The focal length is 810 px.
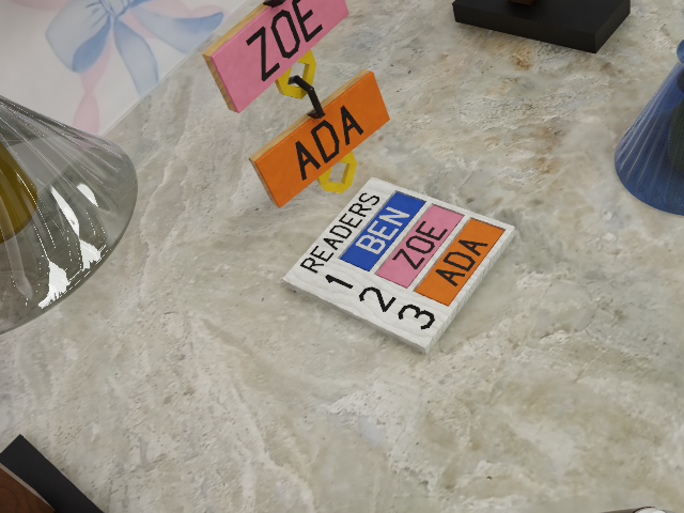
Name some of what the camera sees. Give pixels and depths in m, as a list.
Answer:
- ada plate (321, 137): 0.436 m
- ben slip (367, 243): 0.498 m
- ada slip (446, 285): 0.461 m
- list (425, 320): 0.449 m
- zoe slip (430, 242): 0.485 m
- zoe plate (282, 29): 0.388 m

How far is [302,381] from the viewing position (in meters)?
0.453

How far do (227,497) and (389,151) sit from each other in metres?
0.259

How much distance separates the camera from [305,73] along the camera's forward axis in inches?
16.34

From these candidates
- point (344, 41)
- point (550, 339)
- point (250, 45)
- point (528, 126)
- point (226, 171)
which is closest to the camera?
point (250, 45)

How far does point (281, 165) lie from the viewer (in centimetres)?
42.7

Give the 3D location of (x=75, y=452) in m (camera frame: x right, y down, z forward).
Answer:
(-0.153, 0.113, 0.463)

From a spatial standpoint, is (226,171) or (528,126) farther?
(226,171)

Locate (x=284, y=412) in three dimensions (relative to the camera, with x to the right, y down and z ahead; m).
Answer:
(-0.031, 0.085, 0.443)

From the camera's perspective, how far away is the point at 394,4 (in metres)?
0.673

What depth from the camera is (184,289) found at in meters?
0.524

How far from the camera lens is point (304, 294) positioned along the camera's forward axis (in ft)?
1.616

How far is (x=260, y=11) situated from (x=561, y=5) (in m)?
0.291

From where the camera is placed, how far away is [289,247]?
52.3cm

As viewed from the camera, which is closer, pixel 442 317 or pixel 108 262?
pixel 442 317

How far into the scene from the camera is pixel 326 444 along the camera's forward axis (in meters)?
0.423

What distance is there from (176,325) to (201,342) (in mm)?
25

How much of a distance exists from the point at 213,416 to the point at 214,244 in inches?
5.28
